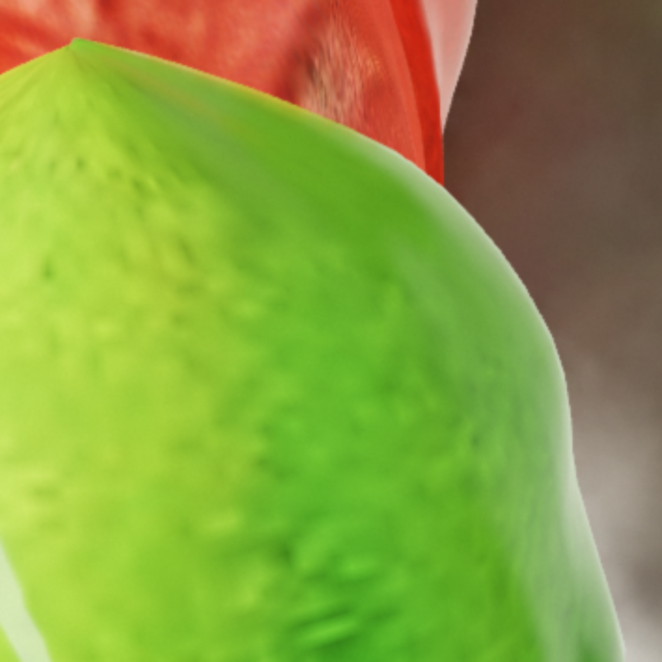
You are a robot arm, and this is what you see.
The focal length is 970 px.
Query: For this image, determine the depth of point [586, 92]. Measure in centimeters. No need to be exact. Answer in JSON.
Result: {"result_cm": 15}
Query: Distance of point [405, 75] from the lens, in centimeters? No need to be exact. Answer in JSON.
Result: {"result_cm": 9}
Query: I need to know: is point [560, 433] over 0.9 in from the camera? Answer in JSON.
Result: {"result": true}
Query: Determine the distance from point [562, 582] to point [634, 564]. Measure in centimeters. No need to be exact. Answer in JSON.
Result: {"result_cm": 14}
